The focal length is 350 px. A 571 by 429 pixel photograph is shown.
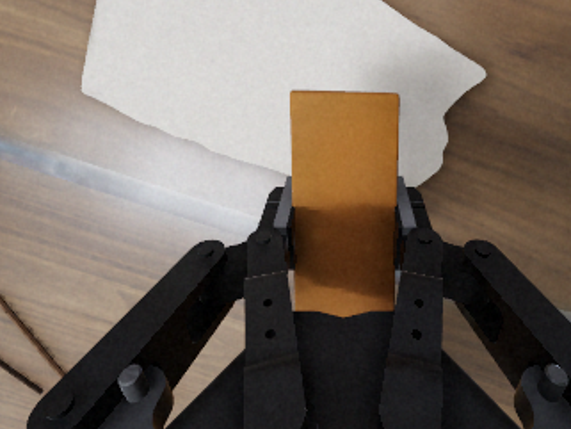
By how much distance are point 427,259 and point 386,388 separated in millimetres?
47

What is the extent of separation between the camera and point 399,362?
0.267 feet

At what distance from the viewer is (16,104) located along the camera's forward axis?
0.284 meters

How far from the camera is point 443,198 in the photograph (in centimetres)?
23.3

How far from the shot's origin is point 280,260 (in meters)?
0.119

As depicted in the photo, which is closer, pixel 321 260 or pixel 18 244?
pixel 321 260

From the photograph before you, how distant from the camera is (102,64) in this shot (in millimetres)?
258

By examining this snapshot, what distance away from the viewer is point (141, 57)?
248 millimetres

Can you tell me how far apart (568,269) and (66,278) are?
375 millimetres

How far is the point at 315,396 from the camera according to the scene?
3.47 inches

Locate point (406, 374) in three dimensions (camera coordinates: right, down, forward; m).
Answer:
(0.028, 0.032, 0.079)

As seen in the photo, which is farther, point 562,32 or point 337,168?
point 562,32

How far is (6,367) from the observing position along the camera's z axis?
1.165 feet

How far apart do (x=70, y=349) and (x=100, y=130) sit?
0.178 metres

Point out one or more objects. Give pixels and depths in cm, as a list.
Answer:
- white cloth (194, 8): 22.8 cm
- orange-brown block (360, 180): 13.2 cm

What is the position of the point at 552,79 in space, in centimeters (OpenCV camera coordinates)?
(18.1, -9.1, 19.0)

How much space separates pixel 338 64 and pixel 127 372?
0.640 ft

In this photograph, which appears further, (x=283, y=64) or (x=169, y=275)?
(x=283, y=64)
